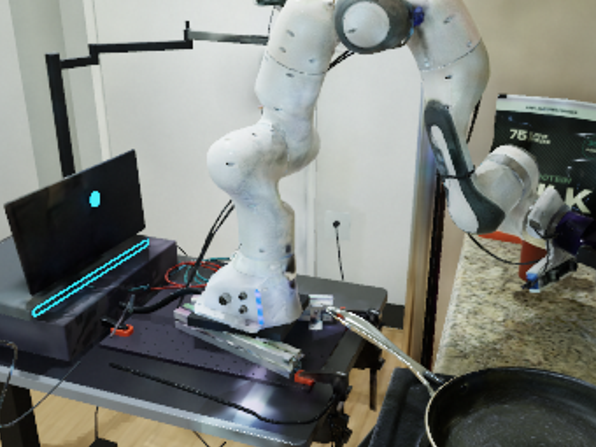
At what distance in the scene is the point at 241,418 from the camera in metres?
1.200

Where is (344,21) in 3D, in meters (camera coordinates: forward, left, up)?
(1.036, -0.068, 0.297)

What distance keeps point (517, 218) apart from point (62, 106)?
116.4 cm

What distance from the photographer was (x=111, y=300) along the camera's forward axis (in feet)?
4.838

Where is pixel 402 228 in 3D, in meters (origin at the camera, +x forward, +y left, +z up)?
(2.866, -0.428, -0.023)

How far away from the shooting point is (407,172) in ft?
9.096

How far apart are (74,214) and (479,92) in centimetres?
82.7

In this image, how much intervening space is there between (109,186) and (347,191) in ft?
4.946

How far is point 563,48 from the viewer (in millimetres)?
1579

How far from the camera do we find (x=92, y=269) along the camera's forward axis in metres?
1.497

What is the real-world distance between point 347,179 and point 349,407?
91.5 centimetres

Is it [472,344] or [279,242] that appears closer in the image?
[472,344]

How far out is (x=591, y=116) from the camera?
1.485 meters

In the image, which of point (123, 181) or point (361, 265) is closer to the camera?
point (123, 181)

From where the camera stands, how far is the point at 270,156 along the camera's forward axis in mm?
1221

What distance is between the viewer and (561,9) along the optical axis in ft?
5.092

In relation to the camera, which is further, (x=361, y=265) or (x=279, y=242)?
(x=361, y=265)

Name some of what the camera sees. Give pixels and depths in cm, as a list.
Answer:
- laptop computer [78, 221]: 143.7 cm
